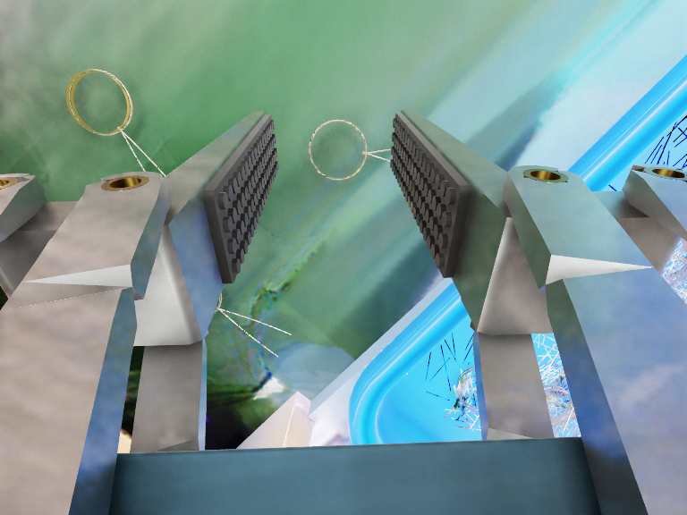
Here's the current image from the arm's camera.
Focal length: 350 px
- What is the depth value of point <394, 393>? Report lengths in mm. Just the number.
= 193
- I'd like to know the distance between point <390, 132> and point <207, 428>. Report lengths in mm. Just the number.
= 199
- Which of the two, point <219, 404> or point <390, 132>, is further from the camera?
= point <219, 404>
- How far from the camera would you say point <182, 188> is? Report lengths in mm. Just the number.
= 60
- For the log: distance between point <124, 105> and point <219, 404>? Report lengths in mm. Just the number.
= 166
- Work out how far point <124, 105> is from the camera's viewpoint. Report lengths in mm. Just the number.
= 160
